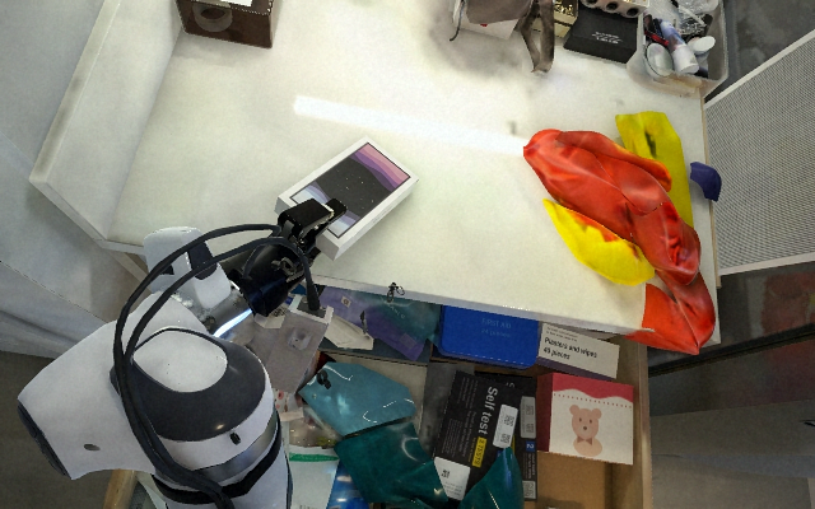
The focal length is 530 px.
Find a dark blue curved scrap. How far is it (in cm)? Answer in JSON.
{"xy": [704, 176], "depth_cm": 78.9}
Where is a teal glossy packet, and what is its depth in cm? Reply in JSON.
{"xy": [345, 400], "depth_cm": 76.8}
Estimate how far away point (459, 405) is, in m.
0.799
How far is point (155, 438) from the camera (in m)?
0.325
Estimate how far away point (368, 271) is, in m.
0.695
